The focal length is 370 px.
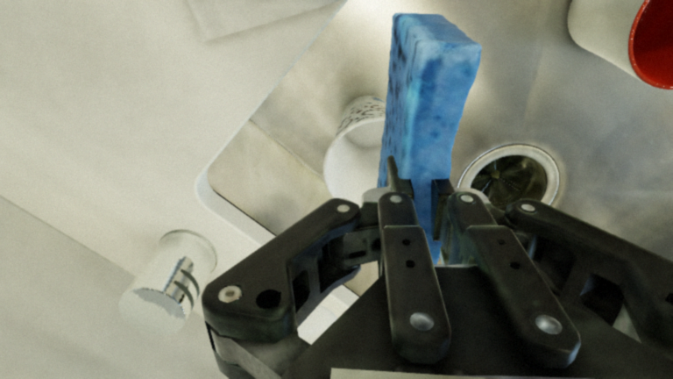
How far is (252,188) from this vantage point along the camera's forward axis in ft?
1.00

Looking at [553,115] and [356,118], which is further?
[553,115]

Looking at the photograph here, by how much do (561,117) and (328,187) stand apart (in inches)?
10.60

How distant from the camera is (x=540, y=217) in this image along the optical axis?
11.5 centimetres

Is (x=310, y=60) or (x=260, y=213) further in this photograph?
(x=310, y=60)

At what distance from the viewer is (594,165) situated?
1.356 ft

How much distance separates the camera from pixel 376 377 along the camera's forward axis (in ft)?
0.22

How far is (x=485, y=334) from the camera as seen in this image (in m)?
0.08

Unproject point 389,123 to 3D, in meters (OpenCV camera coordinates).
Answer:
(0.027, -0.033, 0.185)

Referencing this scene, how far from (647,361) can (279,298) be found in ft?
0.26

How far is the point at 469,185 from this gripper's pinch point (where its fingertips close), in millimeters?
290

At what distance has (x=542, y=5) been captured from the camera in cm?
33.6

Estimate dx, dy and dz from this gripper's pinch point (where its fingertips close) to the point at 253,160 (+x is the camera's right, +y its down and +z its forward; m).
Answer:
(-0.110, -0.019, 0.165)

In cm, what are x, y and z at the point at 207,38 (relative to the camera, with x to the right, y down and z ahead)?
(-6.9, -8.0, 19.5)

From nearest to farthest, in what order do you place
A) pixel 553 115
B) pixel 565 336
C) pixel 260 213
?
pixel 565 336 < pixel 260 213 < pixel 553 115

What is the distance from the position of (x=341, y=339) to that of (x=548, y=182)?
42.8 centimetres

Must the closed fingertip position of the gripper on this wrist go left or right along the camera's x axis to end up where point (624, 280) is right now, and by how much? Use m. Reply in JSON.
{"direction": "right", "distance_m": 0.040}

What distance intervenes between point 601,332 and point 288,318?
0.07 meters

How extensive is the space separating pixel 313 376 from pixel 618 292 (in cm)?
9.6

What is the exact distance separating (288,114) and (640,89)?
35.5 centimetres

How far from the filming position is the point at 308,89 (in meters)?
0.37

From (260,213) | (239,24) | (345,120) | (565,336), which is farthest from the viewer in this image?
(345,120)

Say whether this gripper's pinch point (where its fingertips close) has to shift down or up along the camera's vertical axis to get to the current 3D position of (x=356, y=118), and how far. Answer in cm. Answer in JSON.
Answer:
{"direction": "up", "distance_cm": 5.0}

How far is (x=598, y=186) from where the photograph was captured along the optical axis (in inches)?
16.76

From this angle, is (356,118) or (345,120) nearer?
(356,118)

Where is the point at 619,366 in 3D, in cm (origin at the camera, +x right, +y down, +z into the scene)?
(5.6, 3.5, 7.3)

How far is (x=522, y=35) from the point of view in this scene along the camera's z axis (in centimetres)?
34.9
